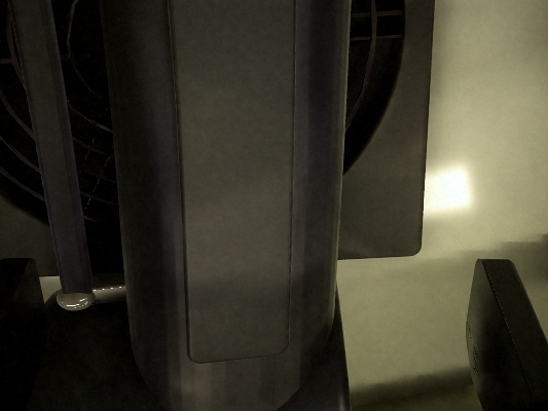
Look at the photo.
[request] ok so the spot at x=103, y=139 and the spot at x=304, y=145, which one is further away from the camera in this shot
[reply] the spot at x=103, y=139
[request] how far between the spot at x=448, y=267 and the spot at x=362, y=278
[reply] 0.025 m
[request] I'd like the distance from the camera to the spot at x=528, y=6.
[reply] 0.177 m
